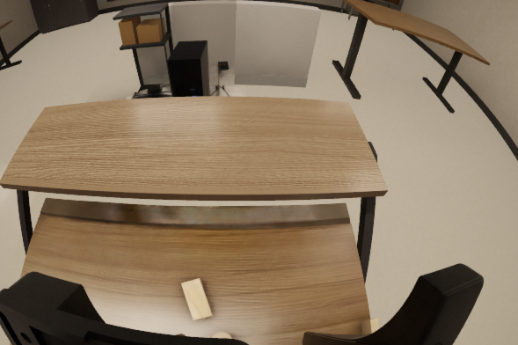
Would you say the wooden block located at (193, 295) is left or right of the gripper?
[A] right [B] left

B

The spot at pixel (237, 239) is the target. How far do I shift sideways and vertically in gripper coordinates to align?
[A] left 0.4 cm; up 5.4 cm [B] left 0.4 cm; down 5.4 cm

B

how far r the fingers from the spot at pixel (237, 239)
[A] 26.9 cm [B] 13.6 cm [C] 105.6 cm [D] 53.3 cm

A

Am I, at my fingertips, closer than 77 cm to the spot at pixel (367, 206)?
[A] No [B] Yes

B

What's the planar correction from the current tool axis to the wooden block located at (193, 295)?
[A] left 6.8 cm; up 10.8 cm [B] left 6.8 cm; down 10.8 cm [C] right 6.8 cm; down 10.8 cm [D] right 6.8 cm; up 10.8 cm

B

